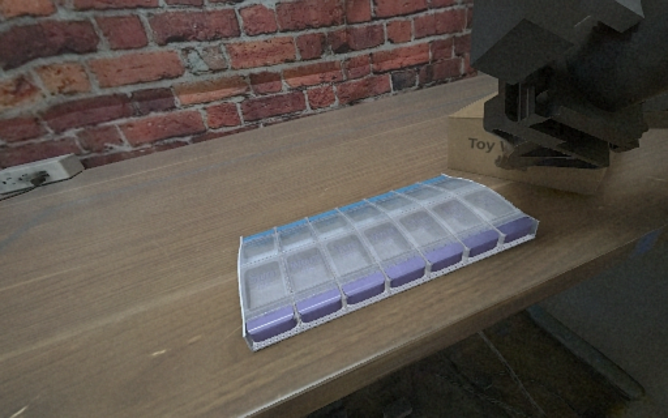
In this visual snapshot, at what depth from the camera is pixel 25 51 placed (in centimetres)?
54.0

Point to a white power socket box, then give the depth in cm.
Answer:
(54, 169), 59.0 cm

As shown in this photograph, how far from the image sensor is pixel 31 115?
60.4 centimetres

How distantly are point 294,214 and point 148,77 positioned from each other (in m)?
0.613

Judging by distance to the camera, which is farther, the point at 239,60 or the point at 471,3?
the point at 471,3

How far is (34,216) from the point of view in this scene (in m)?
0.437

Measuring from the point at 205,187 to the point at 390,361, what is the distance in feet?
1.260

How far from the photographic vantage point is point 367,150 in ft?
1.468

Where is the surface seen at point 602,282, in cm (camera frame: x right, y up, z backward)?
(83.5, -23.0, -80.5)

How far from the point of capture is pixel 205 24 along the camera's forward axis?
2.053ft

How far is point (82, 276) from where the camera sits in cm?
26.4

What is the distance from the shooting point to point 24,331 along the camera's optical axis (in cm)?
21.1

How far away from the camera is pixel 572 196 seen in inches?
9.70

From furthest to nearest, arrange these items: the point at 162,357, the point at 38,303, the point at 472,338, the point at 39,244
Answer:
the point at 472,338, the point at 39,244, the point at 38,303, the point at 162,357

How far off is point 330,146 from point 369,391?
869 millimetres

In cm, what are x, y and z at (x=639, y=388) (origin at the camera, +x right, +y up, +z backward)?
(91.1, -53.4, -76.9)

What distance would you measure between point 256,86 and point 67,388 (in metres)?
0.727

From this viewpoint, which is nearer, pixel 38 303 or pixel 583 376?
pixel 38 303
